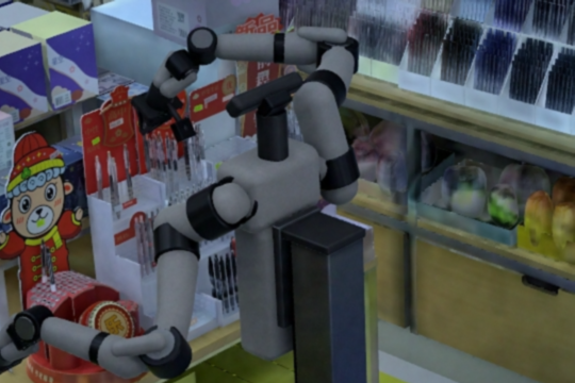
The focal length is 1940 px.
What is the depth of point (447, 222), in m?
5.569
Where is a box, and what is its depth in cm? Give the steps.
Position in the image: (63, 35)
Edges: (46, 13), (79, 101)
Size in pixels = sqrt((79 - 46)**2 + (101 - 13)**2) = 94 px
Physical size ~ 21.4 cm
Distance from the camera = focal length * physical size / size in pixels = 1940 * 21.4 / 94 = 441.7 cm
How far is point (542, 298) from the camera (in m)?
5.398
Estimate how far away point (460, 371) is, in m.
5.609
